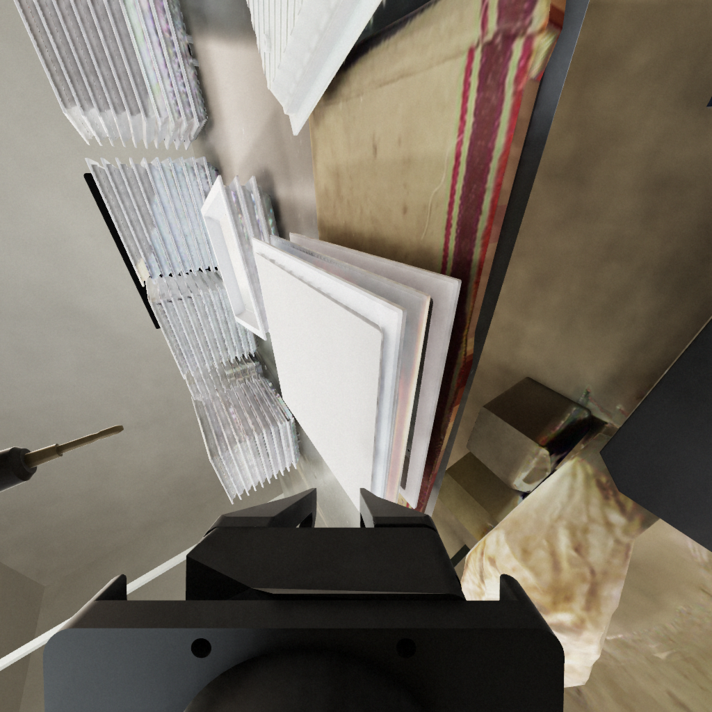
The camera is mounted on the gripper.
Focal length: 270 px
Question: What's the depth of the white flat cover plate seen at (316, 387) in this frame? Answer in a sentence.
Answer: The camera is 8.7 inches from the white flat cover plate seen at (316, 387).

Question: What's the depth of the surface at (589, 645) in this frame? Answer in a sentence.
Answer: The camera is 18.1 inches from the surface at (589, 645).

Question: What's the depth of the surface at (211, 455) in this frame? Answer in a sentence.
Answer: The camera is 21.6 inches from the surface at (211, 455).

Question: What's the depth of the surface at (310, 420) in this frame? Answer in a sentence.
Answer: The camera is 10.5 inches from the surface at (310, 420).

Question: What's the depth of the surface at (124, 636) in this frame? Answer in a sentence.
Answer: The camera is 2.1 inches from the surface at (124, 636).

